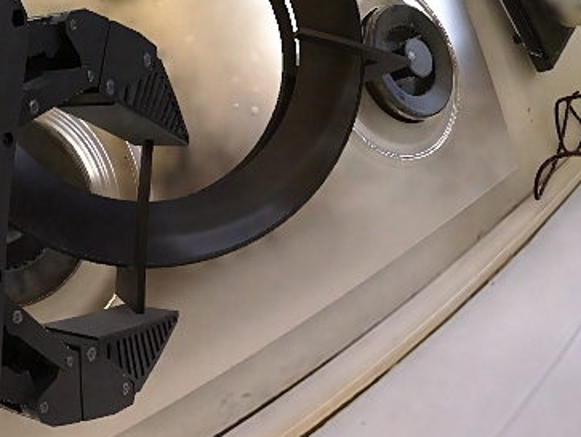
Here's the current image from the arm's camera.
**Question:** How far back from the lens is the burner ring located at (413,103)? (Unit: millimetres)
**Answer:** Roughly 453 mm.

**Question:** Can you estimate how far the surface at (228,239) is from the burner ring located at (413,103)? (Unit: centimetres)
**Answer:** Straight line: 30.1 cm.

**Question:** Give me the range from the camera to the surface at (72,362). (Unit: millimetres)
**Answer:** The camera is 119 mm from the surface at (72,362).

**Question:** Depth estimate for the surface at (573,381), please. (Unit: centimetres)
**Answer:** Approximately 29.0 cm.

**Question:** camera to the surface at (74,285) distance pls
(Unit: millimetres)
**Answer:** Its depth is about 304 mm.

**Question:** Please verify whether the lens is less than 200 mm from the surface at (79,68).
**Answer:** Yes

